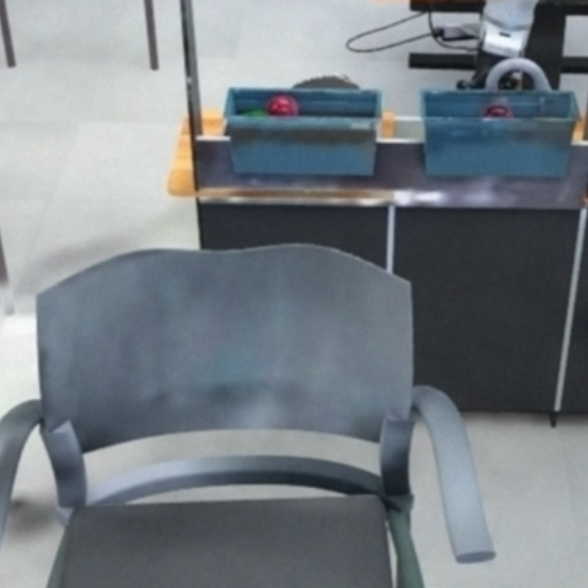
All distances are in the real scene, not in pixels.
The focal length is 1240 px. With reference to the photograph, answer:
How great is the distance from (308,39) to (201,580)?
2522 millimetres

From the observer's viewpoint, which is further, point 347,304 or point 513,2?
point 513,2

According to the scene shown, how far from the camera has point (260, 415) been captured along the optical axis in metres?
1.743

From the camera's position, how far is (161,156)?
10.931 feet

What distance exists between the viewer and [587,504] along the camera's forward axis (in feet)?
7.593

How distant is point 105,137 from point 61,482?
1846mm

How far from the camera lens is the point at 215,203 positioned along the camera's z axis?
85.69 inches

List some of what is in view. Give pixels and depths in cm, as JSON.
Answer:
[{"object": "teal bin", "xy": [552, 148], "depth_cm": 201.9}]

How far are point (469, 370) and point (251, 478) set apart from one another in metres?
0.694

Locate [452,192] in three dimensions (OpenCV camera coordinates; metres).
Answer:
(0.273, -0.175, 2.118)

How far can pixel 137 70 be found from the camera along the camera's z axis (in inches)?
146.82

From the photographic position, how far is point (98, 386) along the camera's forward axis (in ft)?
5.490

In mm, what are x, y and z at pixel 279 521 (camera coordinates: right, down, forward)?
(-20, 315, 1727)

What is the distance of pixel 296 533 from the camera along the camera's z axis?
1.710 m

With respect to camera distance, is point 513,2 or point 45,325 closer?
point 45,325

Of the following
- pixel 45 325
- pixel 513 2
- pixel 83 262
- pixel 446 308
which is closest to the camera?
pixel 45 325

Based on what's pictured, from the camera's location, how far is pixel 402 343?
5.314 ft

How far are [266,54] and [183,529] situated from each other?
233.6cm
